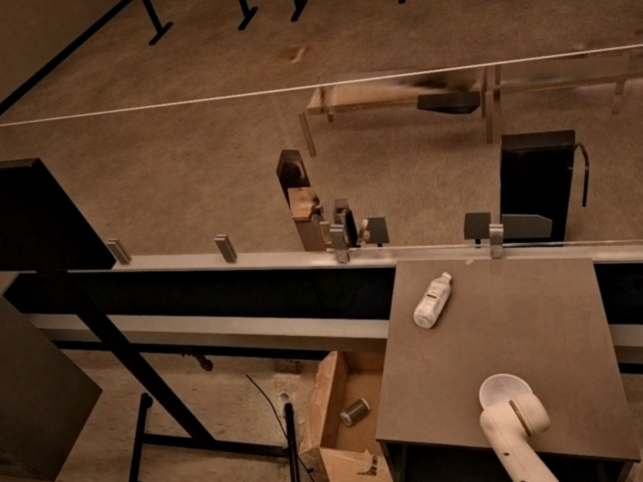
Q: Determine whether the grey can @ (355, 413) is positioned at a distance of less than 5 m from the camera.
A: yes
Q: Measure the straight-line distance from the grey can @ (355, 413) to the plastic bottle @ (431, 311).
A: 0.83 m
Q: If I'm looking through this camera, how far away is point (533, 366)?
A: 1.38 m
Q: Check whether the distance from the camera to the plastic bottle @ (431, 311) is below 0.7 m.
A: no
